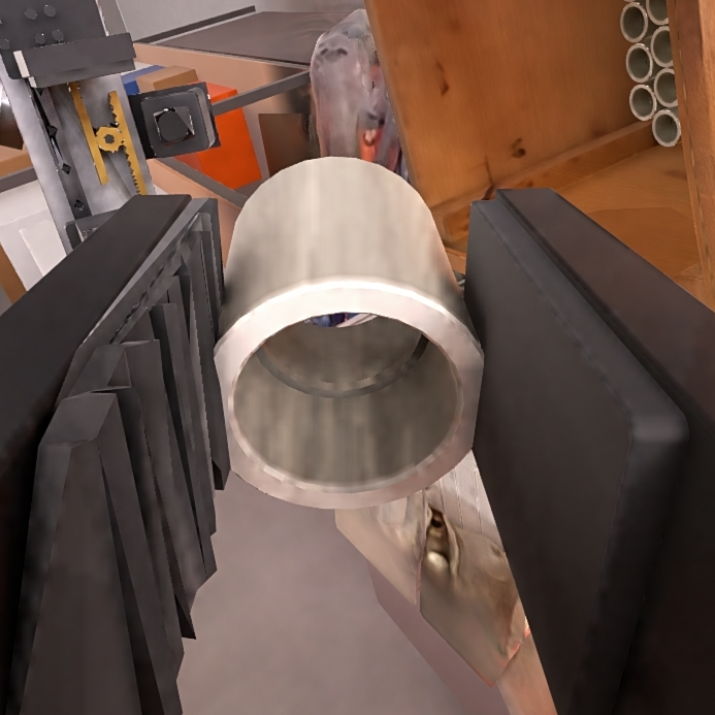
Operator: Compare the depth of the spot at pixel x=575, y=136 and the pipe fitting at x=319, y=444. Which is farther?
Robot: spot at pixel x=575, y=136
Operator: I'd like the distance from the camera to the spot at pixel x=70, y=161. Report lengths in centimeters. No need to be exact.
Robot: 26
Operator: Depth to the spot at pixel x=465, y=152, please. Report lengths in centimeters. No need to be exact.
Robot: 55
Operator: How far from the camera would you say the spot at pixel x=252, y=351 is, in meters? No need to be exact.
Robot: 0.07
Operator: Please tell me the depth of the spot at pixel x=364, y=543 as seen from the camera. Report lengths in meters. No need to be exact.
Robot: 0.62
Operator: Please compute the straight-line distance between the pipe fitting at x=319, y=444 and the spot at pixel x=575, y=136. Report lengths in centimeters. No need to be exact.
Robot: 59
